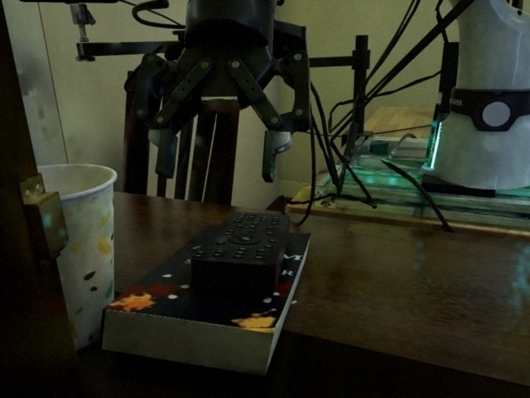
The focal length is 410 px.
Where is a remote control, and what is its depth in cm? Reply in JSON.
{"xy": [242, 263], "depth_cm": 26.9}
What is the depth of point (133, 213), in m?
0.597
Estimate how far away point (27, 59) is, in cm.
104.5
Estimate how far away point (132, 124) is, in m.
1.053
